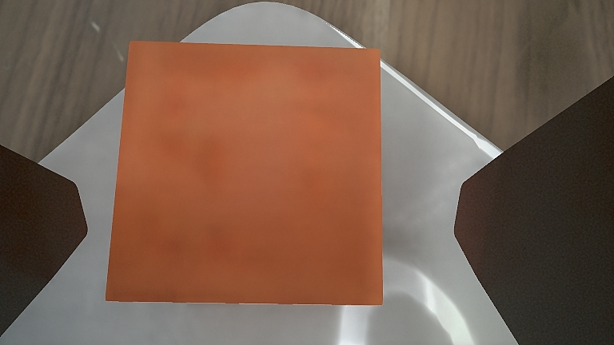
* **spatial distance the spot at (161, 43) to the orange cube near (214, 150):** 26 millimetres
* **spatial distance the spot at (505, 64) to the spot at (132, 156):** 146 millimetres
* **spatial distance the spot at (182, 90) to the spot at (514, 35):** 144 millimetres
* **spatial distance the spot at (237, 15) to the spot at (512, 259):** 119 millimetres
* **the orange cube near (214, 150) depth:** 90 millimetres
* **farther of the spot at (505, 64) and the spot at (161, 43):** The spot at (505, 64)
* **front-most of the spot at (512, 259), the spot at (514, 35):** The spot at (512, 259)
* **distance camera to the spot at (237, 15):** 150 millimetres
